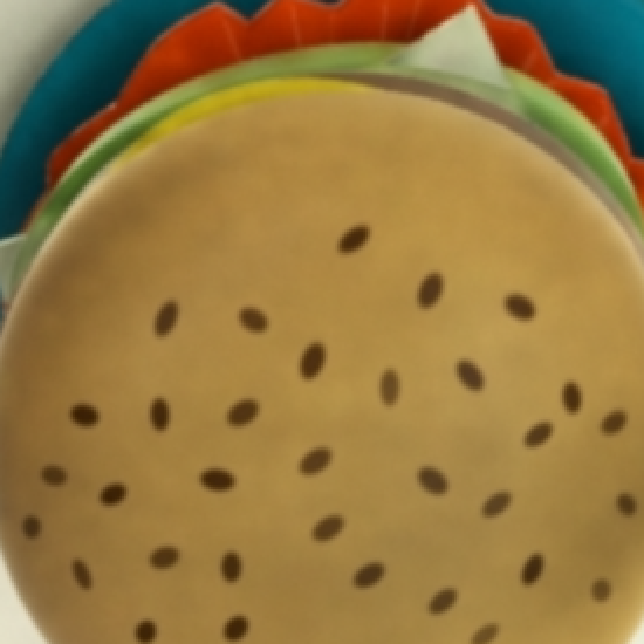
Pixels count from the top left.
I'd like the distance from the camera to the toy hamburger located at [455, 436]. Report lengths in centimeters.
11.3 cm
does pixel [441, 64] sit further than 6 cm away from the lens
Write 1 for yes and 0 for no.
1
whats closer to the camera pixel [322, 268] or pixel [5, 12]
pixel [322, 268]
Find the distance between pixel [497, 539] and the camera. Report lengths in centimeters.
11.6 cm
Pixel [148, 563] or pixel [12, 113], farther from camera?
pixel [12, 113]
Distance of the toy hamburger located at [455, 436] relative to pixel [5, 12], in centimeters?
9.1 cm
